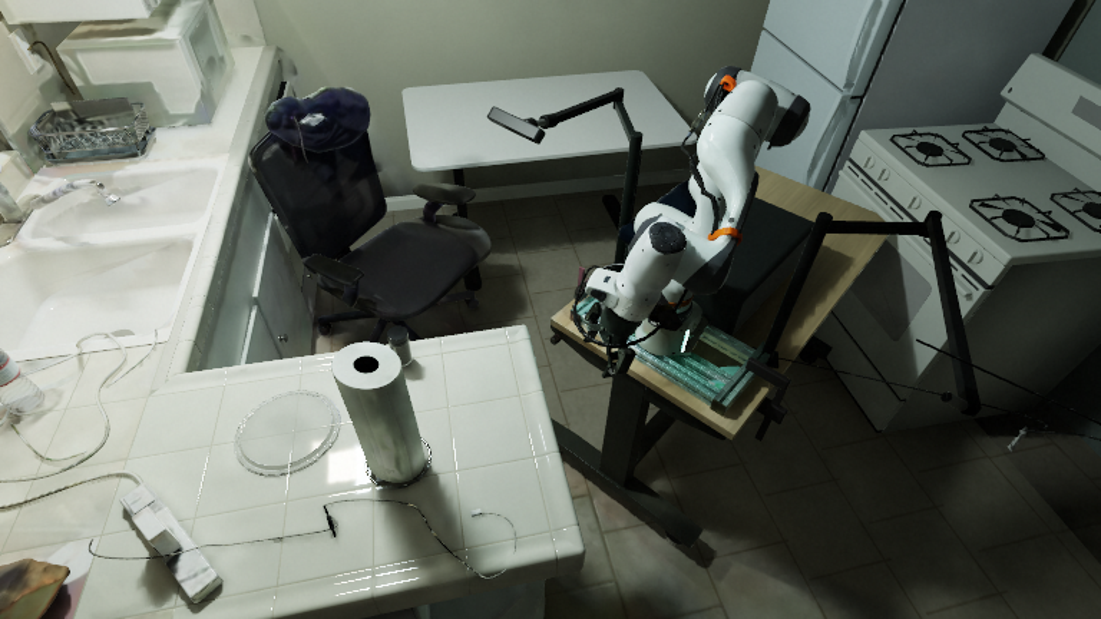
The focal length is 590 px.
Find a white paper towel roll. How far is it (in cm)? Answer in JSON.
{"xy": [380, 414], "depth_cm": 95.8}
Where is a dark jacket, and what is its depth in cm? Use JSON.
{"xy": [317, 113], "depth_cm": 190.3}
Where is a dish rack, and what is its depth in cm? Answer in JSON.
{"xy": [125, 141], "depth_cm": 189.4}
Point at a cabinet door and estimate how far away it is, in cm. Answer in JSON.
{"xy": [281, 294], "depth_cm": 212.5}
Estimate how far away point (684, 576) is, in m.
1.91
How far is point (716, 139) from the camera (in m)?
1.09
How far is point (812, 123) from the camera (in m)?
2.37
